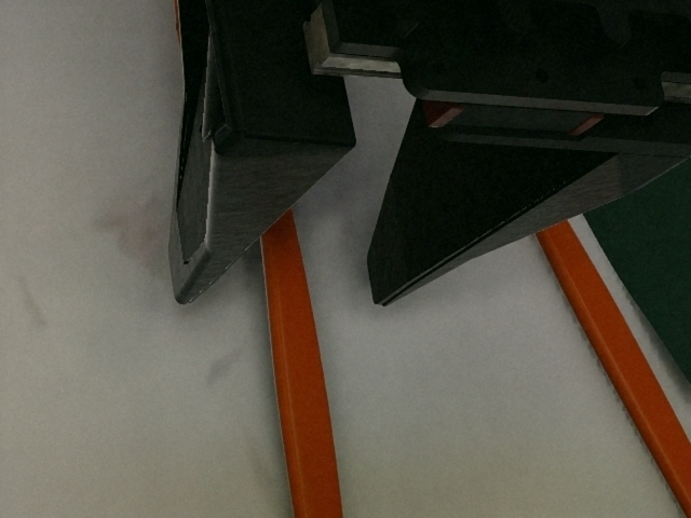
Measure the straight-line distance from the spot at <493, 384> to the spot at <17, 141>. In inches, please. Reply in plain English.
approx 4.6 in
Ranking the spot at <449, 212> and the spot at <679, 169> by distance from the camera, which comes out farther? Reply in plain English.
The spot at <679, 169>.
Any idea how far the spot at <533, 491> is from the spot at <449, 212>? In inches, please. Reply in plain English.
~2.8 in
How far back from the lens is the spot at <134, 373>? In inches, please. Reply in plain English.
Approximately 13.0 in.
